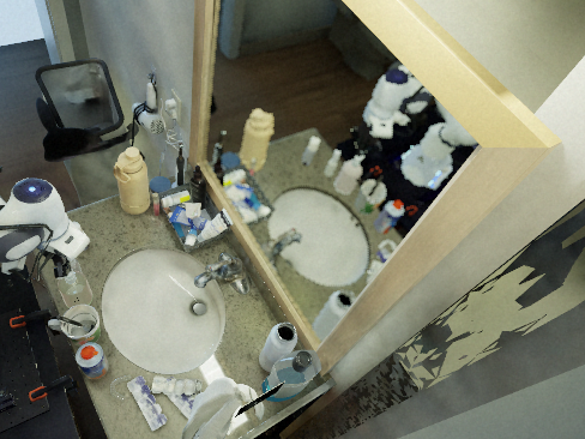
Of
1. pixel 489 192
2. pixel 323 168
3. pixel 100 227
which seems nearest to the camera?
pixel 489 192

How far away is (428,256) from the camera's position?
75.3cm

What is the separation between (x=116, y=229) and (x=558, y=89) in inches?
52.46

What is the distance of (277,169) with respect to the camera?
111.9 centimetres

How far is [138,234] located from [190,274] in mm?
223

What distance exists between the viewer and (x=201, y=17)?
1.120 metres

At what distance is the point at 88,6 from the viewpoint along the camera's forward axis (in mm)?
2121

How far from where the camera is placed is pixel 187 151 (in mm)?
1678

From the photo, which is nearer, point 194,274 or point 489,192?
point 489,192

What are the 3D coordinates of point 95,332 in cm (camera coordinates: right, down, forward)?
(-52.9, 30.4, 125.7)

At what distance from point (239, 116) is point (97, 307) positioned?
2.295 feet

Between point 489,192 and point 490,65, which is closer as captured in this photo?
point 490,65

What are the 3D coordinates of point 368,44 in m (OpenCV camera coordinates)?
(0.116, -0.266, 0.714)

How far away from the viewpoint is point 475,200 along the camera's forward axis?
0.631 metres

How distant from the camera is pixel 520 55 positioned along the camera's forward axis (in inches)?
20.94

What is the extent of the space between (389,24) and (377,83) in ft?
0.338

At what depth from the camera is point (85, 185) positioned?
7.230 feet
